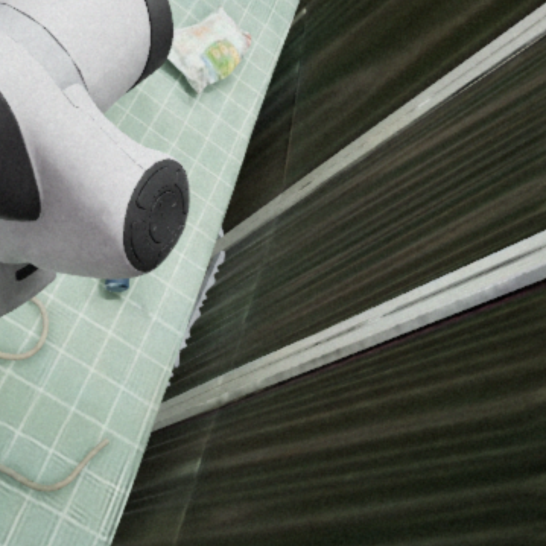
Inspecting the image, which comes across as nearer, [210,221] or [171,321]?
[171,321]

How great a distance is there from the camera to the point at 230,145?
1047mm

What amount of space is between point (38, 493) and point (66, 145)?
46.3 cm

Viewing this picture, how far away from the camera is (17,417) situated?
0.736m

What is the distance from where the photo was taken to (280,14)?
1.231 metres

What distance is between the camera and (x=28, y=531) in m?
0.707

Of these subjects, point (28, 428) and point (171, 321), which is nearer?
point (28, 428)

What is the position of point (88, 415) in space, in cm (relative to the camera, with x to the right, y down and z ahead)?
(-19.8, 15.2, 78.1)

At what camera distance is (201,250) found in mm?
948

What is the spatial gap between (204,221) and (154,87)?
0.209 meters

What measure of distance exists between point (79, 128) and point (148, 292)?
19.95 inches

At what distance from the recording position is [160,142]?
3.185 feet

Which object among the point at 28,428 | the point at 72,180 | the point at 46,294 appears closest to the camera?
the point at 72,180

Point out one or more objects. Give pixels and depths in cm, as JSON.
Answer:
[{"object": "white snack bag", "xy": [219, 44], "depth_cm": 104.8}]

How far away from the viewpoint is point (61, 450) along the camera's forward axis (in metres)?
0.752

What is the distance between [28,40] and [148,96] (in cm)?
63.2

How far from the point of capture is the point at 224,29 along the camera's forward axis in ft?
3.512

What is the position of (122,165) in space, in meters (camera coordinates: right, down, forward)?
(-0.084, -0.060, 0.395)
